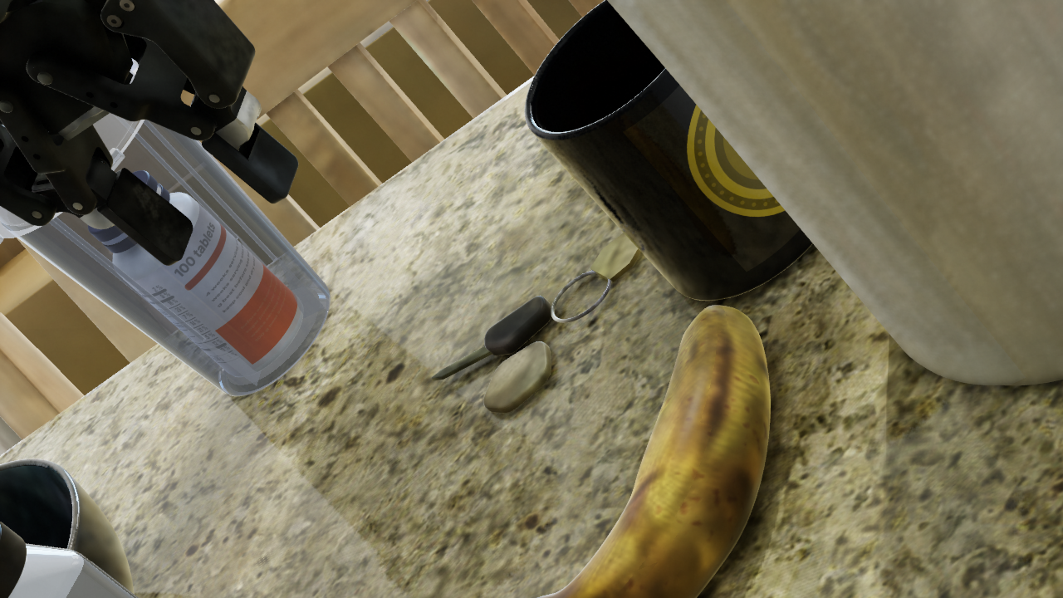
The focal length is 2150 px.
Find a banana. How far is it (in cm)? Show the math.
Position in the image: (727, 403)
Endpoints: (643, 456), (749, 515)
Span in pixels = √((749 - 643)² + (515 - 456)²) = 121 px
Real span ≈ 4.1 cm
Distance = focal length · real span / span in pixels = 2150 · 4.1 / 121 = 72.9 cm
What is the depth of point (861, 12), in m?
0.591
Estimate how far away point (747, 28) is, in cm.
60.6
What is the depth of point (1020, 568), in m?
0.641
